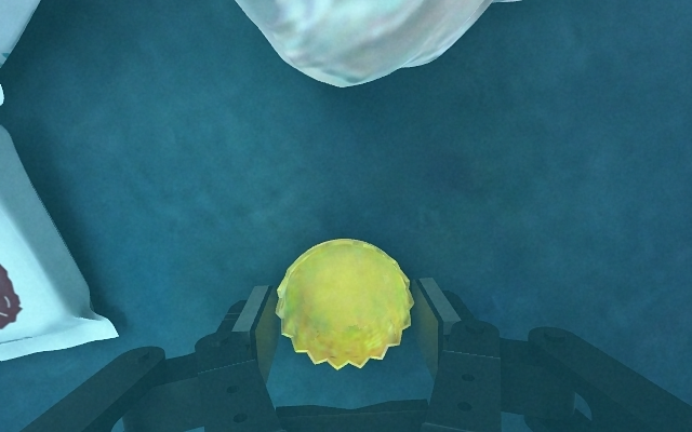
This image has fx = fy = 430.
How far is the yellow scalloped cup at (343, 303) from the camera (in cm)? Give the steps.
Real size ≈ 4.7 cm
Edge pixels: (286, 272), (401, 336)
Size in pixels = √((401 − 286)² + (336 − 272)²) = 132 px
Depth = focal length × real size ÷ size in pixels = 430 × 4.7 ÷ 132 = 15.3 cm
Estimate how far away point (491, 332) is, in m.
0.11
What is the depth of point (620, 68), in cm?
15.6
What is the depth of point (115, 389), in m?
0.09
